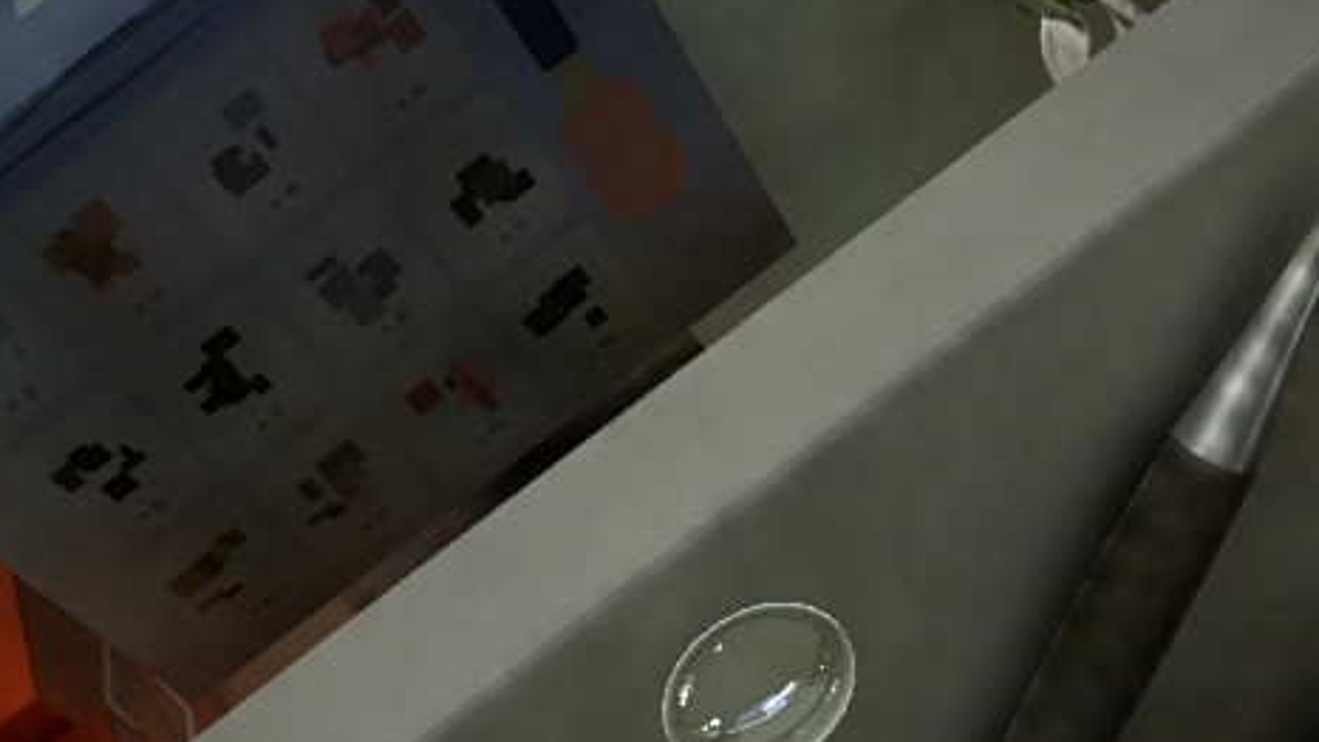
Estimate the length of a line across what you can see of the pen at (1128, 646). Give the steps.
True span ~ 1.1 cm
Endpoints: (1067, 615), (1163, 664)
Span in the image = sqrt((1163 - 1067)**2 + (664 - 615)**2) = 108 px
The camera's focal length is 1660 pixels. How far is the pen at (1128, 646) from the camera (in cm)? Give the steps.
Distance = focal length * true span / span in the image = 1660 * 1.1 / 108 = 16.9 cm
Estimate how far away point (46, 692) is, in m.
0.38
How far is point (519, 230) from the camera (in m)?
0.38
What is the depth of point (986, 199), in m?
0.15
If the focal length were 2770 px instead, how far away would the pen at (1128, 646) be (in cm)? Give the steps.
Distance = focal length * true span / span in the image = 2770 * 1.1 / 108 = 28.2 cm
